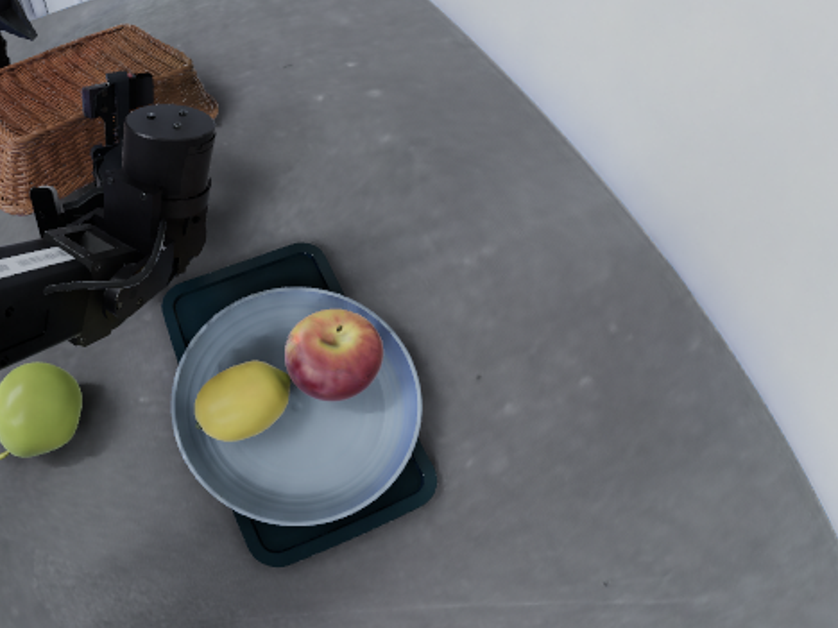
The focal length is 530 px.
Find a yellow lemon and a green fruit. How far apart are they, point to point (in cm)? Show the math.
Yellow lemon: at (255, 405), depth ≈ 36.3 cm
Green fruit: at (40, 390), depth ≈ 34.2 cm
Gap across the image ≈ 17.1 cm
Depth gap = 36.3 - 34.2 = 2.1 cm
Total distance = √(gap across the image² + depth gap²) = √(17.1² + 2.1²) = 17.2 cm
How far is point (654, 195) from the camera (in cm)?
54.4
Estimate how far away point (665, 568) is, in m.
0.364
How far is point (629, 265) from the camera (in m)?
0.540
